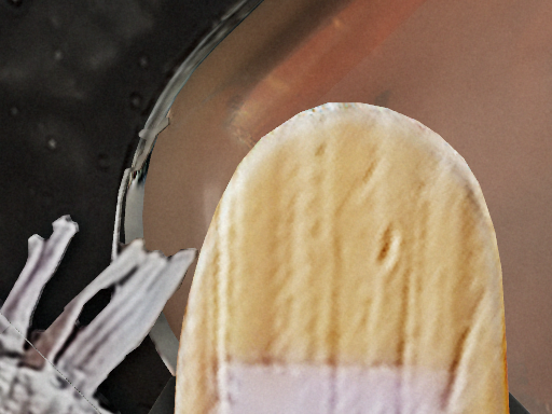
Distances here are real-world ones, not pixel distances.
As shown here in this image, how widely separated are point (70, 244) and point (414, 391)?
4.54 inches

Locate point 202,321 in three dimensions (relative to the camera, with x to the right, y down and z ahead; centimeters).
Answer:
(-1.3, 2.1, 9.2)

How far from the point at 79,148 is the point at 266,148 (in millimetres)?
91

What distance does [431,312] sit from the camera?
0.089 meters

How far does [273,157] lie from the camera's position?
0.086m

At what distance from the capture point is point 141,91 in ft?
0.504

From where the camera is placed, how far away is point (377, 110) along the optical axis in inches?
3.44

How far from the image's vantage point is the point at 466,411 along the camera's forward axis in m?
0.091

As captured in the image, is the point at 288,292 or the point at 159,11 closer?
the point at 288,292

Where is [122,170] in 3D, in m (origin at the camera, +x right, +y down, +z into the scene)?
(-0.047, -0.011, 0.157)

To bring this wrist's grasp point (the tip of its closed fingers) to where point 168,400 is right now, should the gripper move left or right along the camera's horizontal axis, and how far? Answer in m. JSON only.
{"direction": "left", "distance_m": 0.034}

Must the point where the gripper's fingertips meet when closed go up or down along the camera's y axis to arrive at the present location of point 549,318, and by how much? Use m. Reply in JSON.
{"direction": "down", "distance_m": 0.023}

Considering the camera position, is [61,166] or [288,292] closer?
[288,292]

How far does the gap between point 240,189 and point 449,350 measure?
46 mm

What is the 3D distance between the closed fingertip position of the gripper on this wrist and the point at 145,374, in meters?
0.076

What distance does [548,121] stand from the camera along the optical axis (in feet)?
0.952

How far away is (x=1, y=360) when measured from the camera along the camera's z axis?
16.0 centimetres

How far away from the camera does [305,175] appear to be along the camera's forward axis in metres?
0.087

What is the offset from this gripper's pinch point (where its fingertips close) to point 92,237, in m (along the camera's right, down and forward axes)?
(-0.070, -0.032, 0.045)

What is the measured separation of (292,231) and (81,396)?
0.368ft

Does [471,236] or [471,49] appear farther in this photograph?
[471,49]

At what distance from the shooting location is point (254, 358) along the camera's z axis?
90 millimetres

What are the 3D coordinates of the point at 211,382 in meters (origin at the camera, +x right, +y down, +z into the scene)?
(-0.012, 0.032, 0.092)

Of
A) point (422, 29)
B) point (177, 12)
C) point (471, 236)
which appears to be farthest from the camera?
point (422, 29)

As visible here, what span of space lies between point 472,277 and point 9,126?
0.457 feet

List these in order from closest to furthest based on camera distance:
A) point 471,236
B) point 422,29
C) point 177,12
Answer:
1. point 471,236
2. point 177,12
3. point 422,29

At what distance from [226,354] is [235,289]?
0.47 inches
